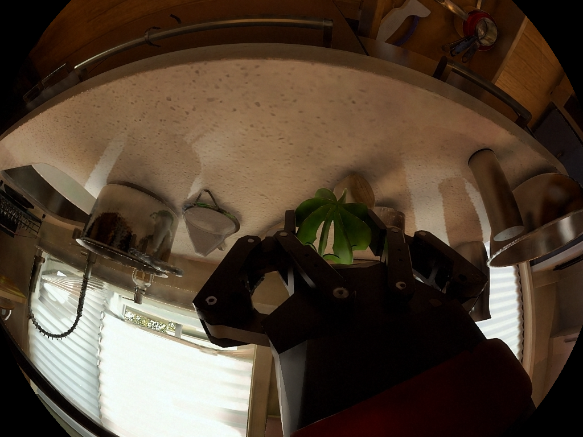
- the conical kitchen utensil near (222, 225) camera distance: 295 mm
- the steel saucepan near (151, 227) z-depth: 258 mm
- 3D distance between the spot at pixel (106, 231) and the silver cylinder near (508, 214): 428 mm
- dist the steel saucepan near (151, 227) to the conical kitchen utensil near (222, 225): 107 mm
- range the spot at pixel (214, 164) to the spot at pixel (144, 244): 156 mm
